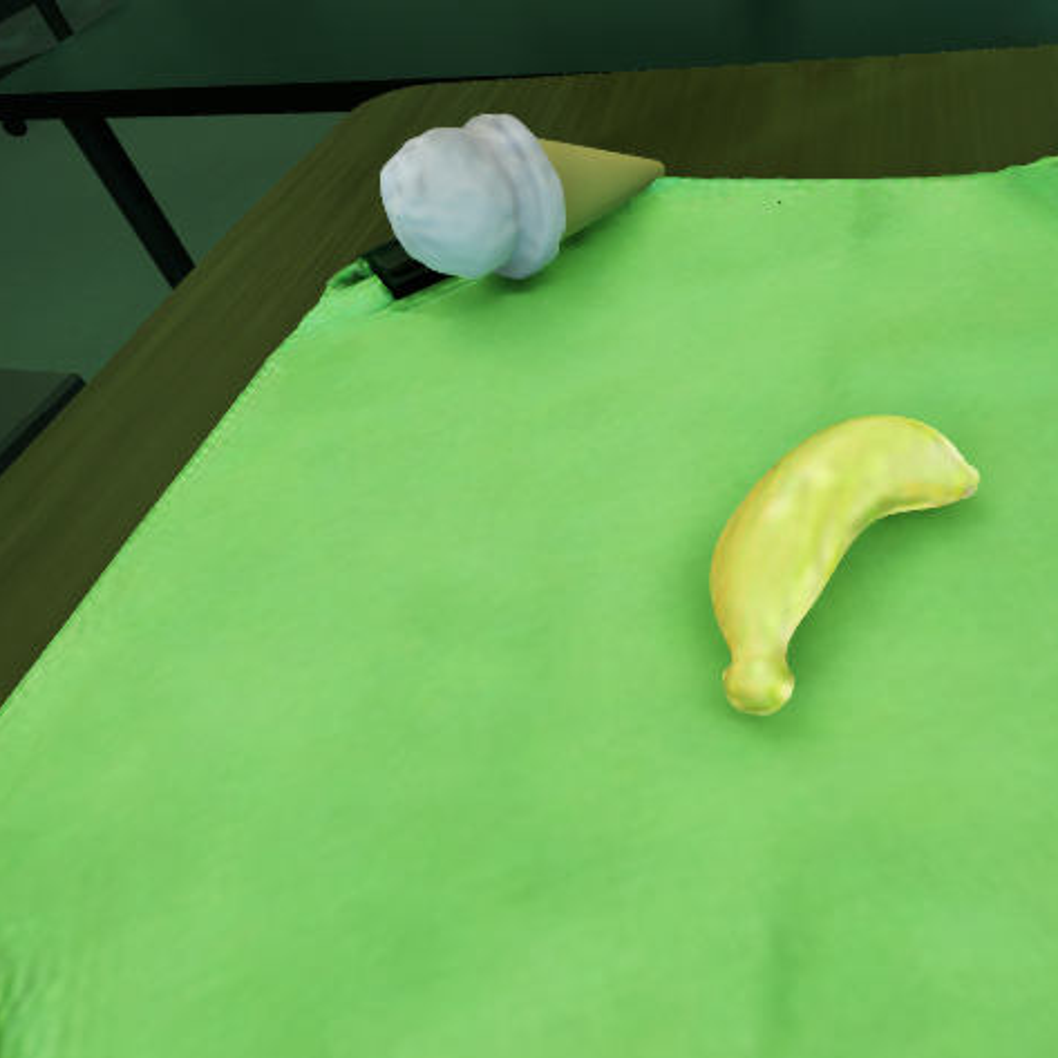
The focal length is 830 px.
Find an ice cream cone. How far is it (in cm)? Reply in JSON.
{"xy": [499, 195], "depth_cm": 19.5}
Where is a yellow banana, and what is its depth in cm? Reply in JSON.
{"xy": [851, 482], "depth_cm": 13.9}
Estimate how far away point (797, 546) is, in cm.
13.2
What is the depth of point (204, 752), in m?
0.14
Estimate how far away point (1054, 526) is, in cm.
15.1
